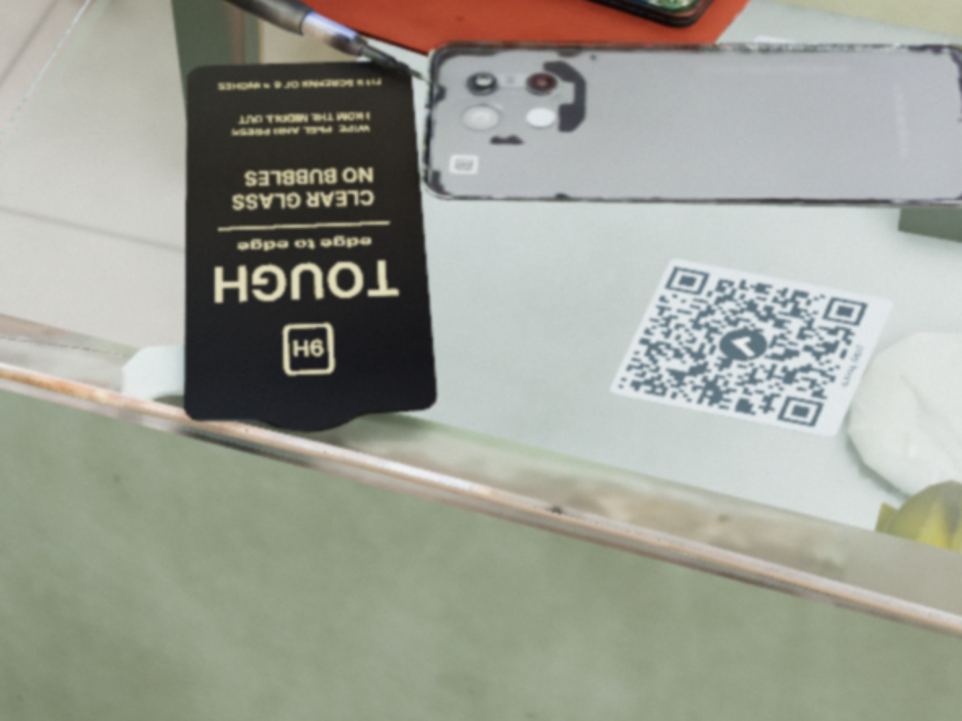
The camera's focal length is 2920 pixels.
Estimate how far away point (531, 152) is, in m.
0.88
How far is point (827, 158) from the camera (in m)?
0.87
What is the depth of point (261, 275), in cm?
85.5
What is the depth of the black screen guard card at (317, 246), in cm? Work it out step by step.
True size ≈ 7.1 cm
Edge pixels: (185, 250), (424, 244)
Size in pixels = sqrt((424 - 185)^2 + (250 - 244)^2) = 239 px
Depth = focal length * true size / size in pixels = 2920 * 7.1 / 239 = 86.7 cm
